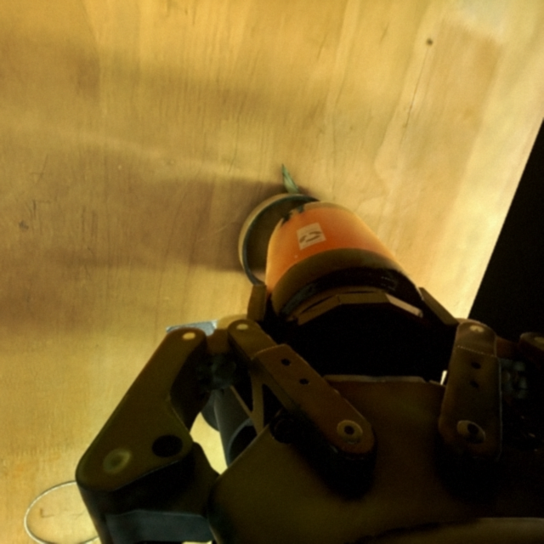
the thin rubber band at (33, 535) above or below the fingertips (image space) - Below.
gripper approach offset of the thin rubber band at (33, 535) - 2.4 centimeters.
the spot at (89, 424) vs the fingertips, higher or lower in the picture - Lower.
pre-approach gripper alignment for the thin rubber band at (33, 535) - Left: 24.7 centimeters, down: 25.4 centimeters.
